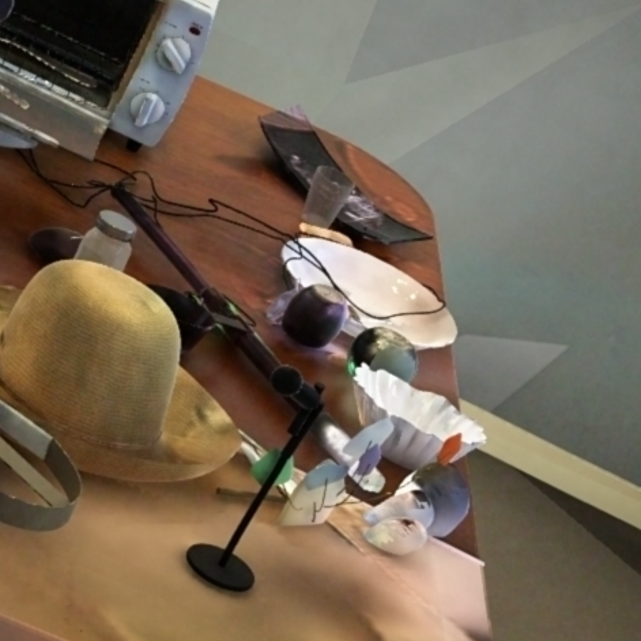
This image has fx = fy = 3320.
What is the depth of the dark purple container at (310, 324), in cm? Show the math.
Actual size ≈ 7.4 cm
Opposite edges: (299, 344), (331, 287)
Size in the image = √((331 − 299)² + (344 − 287)²) = 65 px
Depth = focal length × actual size / size in the image = 3320 × 7.4 / 65 = 378.0 cm
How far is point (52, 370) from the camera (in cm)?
312.5
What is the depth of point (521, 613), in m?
5.24
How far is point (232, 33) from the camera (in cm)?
553.0
